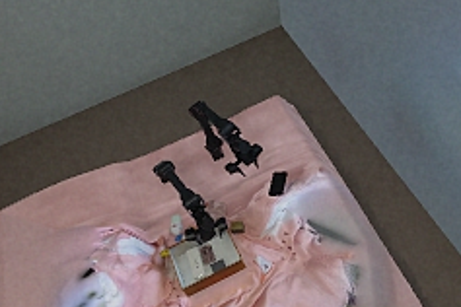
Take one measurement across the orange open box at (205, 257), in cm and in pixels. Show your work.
True span ≈ 30.8 cm
Opposite edges: (175, 273), (235, 243)
Span in the image = √((235 − 175)² + (273 − 243)²) = 67 px
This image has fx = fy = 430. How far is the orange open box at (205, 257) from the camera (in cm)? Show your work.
Distance from the camera = focal length × true span ÷ span in the image = 430 × 30.8 ÷ 67 = 197.7 cm
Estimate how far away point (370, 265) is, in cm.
180.3
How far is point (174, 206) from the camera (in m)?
2.20
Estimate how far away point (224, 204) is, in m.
2.10
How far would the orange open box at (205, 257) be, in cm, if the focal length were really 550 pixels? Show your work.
Distance from the camera = focal length × true span ÷ span in the image = 550 × 30.8 ÷ 67 = 252.8 cm
